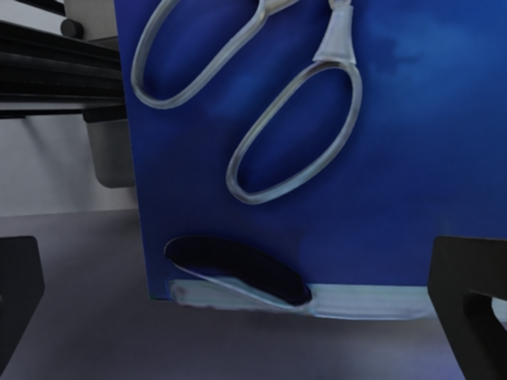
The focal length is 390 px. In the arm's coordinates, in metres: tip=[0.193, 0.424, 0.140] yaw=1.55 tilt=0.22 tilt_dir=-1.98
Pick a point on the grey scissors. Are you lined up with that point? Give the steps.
Grey scissors: at (334, 55)
Spot straight below the gripper: (295, 170)
Error right in the picture ≈ 0.019 m
Error up in the picture ≈ 0.059 m
Picture right, in the arm's axes = (cos(yaw), sin(yaw)) = (cos(1.55), sin(1.55)) = (0.021, 1.000)
Picture up, in the arm's axes = (-sin(yaw), cos(yaw)) = (-1.000, 0.021)
Move = error right × picture right + error up × picture up = 0.019 × (0.021, 1.000) + 0.059 × (-1.000, 0.021) = (-0.059, 0.020) m
New position = tip + move = (0.193, 0.424) + (-0.059, 0.020) = (0.134, 0.444) m
Length of the move = √((-0.059)² + 0.020²) = 0.062 m
Lined up (within 0.02 m)? 0.062 ≥ 0.02, so no
